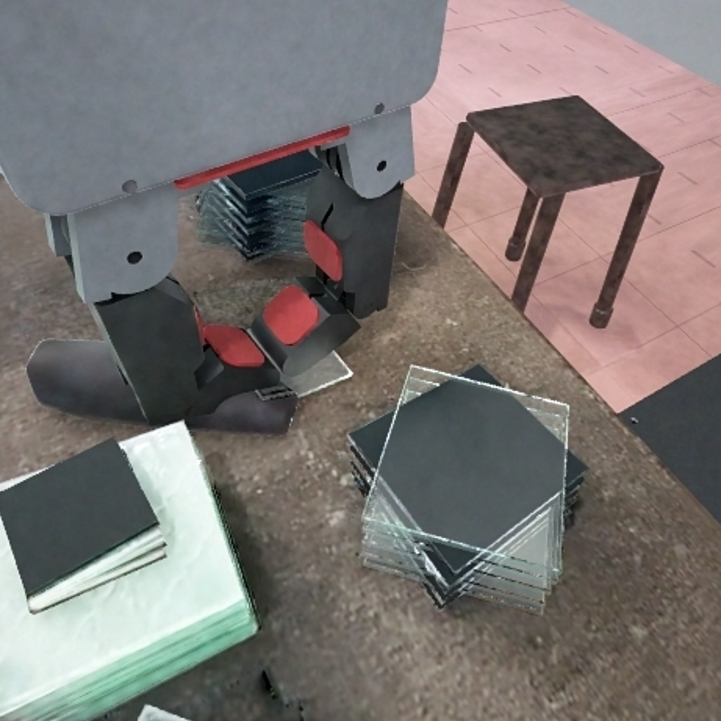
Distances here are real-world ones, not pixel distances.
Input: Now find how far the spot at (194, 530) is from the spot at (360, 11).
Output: Approximately 21.8 centimetres
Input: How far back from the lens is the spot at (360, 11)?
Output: Approximately 20.8 centimetres
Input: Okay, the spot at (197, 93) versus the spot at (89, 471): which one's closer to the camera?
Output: The spot at (197, 93)
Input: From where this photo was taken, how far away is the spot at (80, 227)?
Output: Approximately 20.3 centimetres
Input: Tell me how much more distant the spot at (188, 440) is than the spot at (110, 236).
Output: Approximately 6.2 centimetres
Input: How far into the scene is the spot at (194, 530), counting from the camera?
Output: Approximately 25.0 centimetres
